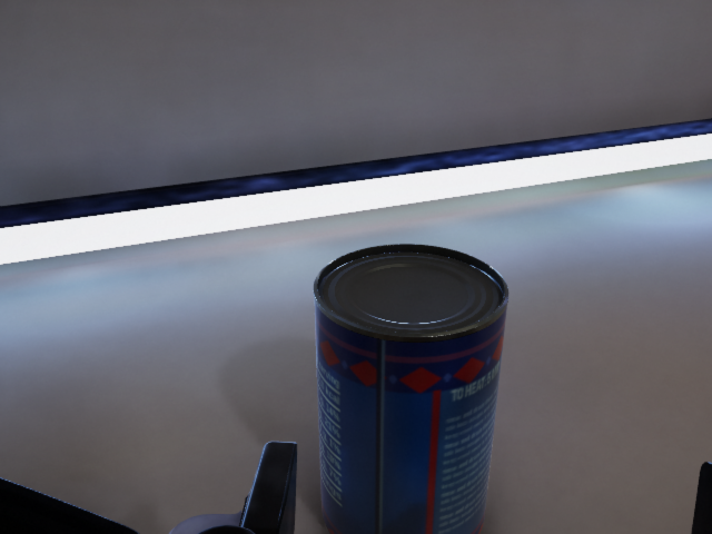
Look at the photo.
[INFO] distance between point column 458, row 477 and the blue can at pixel column 403, row 395 (cm): 5
[INFO] viewer distance to the blue can at pixel column 403, row 395 (cm): 25
[INFO] distance point column 361, row 343 to point column 134, row 263 (cm): 35
